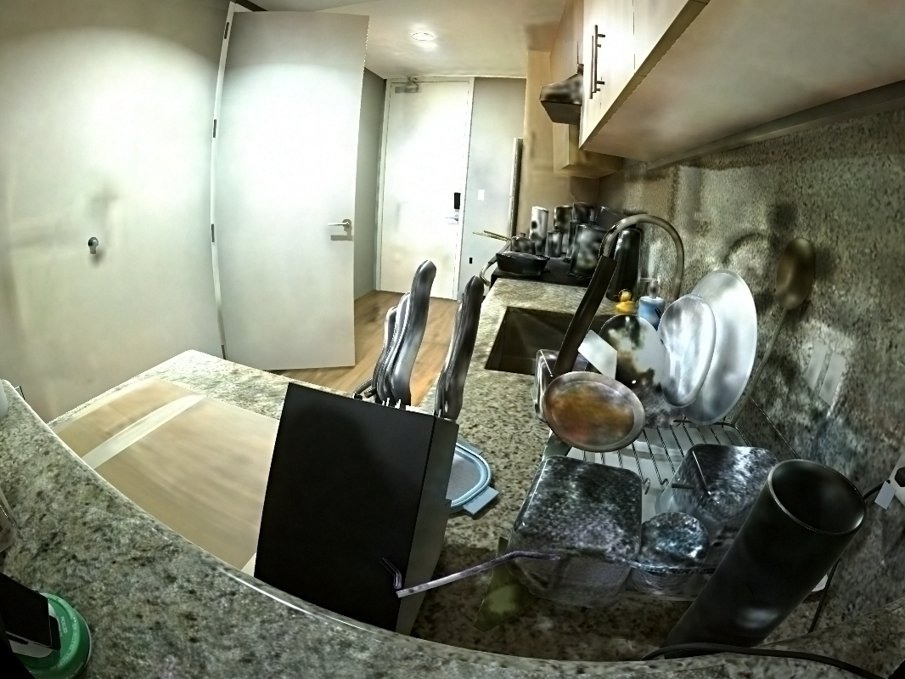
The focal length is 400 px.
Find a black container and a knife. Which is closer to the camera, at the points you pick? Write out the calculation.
Black container: pixel (748, 602), depth ≈ 16.0 cm
Knife: pixel (457, 381), depth ≈ 31.4 cm
Comparison: 16.0 < 31.4
Closer to the camera: black container
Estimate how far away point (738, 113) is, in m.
0.552
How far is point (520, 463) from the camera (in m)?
0.536
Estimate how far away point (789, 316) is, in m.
0.487
